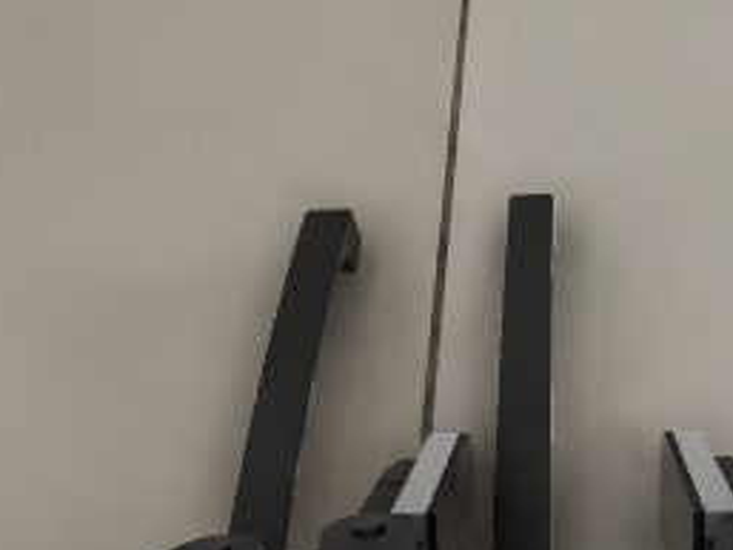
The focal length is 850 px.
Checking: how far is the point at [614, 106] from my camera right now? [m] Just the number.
0.222
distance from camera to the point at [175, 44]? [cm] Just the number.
27.1
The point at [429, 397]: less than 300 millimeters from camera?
yes
